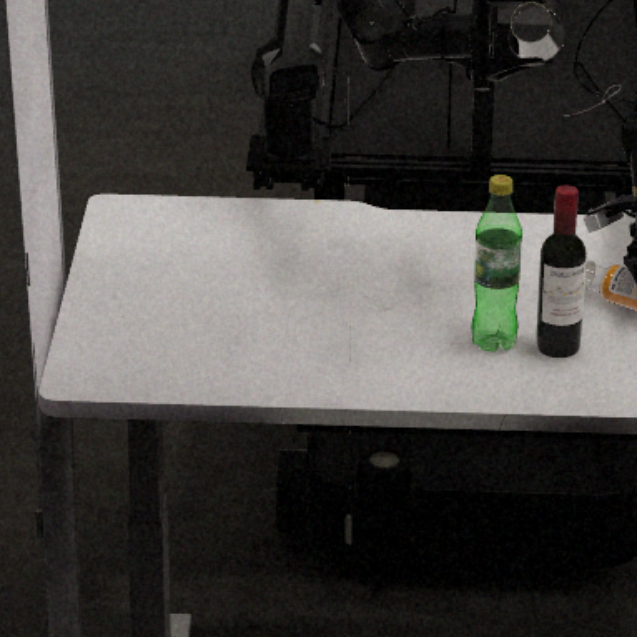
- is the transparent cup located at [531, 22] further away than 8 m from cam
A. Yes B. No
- B. No
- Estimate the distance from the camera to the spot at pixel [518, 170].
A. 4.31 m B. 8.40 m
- A. 4.31 m
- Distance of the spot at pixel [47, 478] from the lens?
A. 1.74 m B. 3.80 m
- B. 3.80 m
